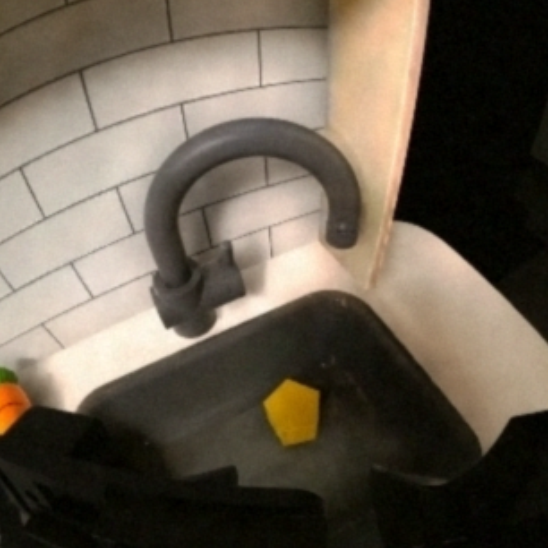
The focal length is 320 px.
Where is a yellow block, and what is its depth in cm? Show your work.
Position in the image: (283, 412)
Endpoints: (265, 411), (318, 414)
Span in the image = √((318 - 265)² + (414 - 411)²) = 53 px
Real span ≈ 3.6 cm
Distance from the camera = focal length · real span / span in the image = 320 · 3.6 / 53 = 21.7 cm
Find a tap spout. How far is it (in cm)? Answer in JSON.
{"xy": [310, 147], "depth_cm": 14.2}
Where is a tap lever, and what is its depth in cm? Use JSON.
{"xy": [228, 271], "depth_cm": 21.3}
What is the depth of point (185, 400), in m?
0.23
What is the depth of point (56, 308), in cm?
19.1
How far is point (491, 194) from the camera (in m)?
1.29
